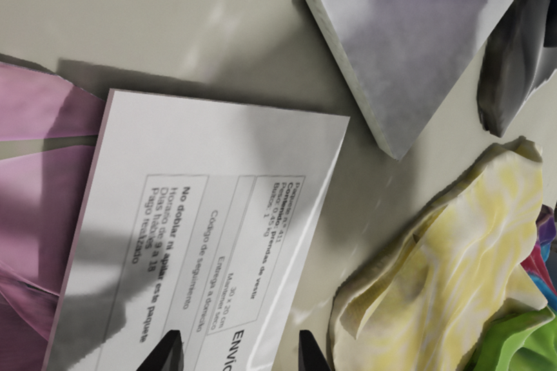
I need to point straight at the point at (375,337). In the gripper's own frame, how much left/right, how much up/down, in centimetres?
7.5 to the right; 12.1 down
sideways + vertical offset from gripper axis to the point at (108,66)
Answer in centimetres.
3.3 to the left; 7.6 up
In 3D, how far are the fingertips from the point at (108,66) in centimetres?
8.6
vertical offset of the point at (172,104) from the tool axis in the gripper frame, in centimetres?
6.7 up
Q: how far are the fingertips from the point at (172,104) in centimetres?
7.2
